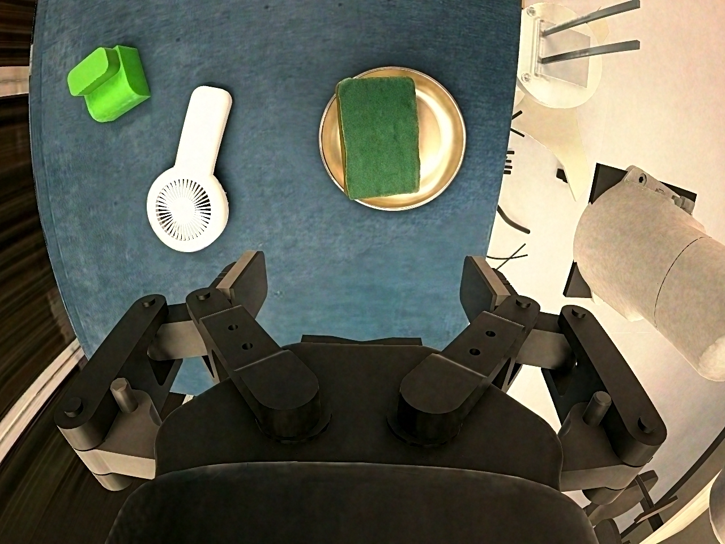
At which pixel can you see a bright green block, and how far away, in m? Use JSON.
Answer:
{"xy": [121, 86], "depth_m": 0.253}

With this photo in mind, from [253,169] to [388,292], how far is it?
19.9 centimetres

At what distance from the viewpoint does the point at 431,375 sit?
62 millimetres

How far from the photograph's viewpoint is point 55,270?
376 mm

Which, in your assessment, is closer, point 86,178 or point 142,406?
point 142,406

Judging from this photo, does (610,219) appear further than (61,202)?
No

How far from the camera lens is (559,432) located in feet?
0.233

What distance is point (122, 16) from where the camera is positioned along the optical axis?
24.6cm

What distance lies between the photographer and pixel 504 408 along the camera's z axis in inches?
2.52

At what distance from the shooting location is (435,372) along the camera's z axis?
63mm

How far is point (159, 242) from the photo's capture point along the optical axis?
36.6cm

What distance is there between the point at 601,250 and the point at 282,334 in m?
0.388

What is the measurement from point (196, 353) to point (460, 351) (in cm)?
8.2

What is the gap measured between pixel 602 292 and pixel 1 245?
33.47 inches

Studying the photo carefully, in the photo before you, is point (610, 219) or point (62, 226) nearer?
point (610, 219)

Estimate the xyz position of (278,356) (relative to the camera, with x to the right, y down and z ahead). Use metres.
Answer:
(-0.017, 0.017, 0.066)

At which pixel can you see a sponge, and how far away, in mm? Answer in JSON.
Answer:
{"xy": [386, 121], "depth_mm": 276}

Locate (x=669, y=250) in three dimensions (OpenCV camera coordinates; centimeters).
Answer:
(27.7, -2.0, 22.7)

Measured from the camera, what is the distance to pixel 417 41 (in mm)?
276
